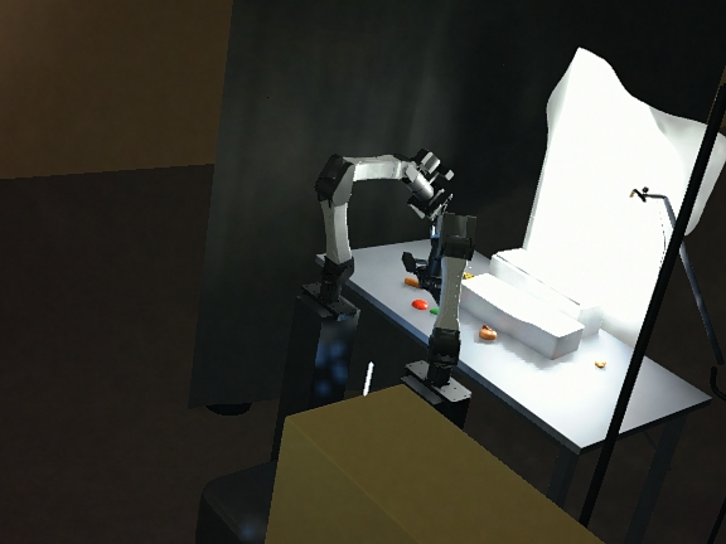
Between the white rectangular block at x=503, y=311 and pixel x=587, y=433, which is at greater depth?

The white rectangular block at x=503, y=311.

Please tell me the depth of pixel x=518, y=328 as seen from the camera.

About 291 cm.

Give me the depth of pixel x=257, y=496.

About 286 cm.

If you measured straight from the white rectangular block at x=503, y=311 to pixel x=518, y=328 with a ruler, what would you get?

About 7 cm.

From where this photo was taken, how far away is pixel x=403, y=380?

About 260 cm.

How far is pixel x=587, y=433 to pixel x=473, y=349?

About 46 cm.

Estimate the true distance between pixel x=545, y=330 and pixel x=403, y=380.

About 50 cm.

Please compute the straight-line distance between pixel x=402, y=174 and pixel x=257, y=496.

About 104 cm.

